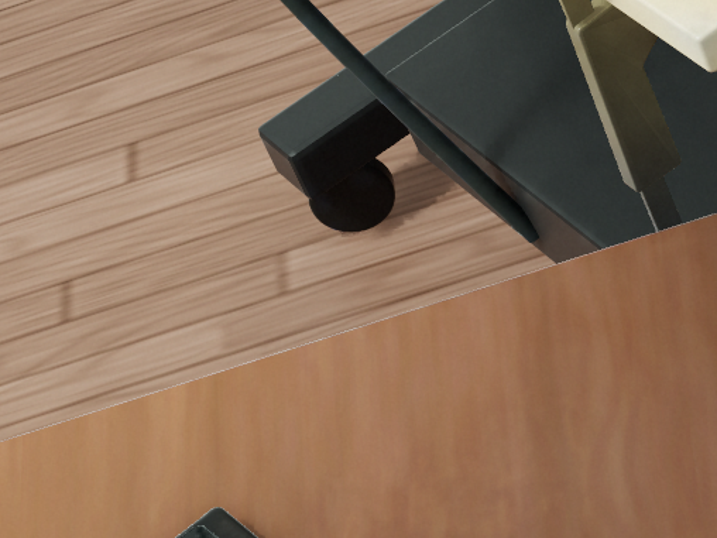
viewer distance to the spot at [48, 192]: 3.86 m.
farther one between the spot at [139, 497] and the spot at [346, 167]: The spot at [346, 167].
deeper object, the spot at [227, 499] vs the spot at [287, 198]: The spot at [287, 198].
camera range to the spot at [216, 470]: 2.26 m.
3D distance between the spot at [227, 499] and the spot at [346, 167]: 1.35 m.
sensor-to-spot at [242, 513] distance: 2.23 m.
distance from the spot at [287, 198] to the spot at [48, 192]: 0.26 m.
